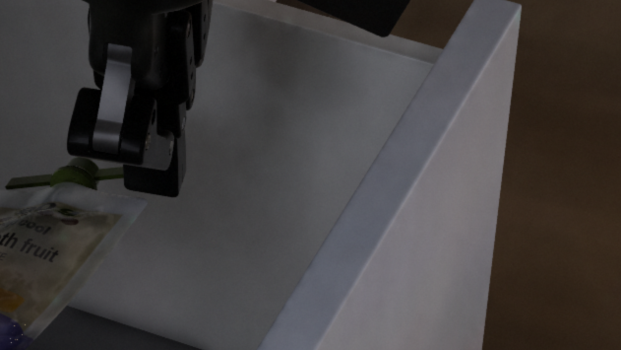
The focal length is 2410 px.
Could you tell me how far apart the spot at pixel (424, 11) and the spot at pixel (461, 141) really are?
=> 62.2 cm
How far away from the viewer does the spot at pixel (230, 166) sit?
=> 107.9 cm
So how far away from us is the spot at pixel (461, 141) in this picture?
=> 95.4 cm
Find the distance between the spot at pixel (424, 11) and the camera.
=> 156.8 cm
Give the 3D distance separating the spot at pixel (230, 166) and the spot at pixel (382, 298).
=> 19.4 cm
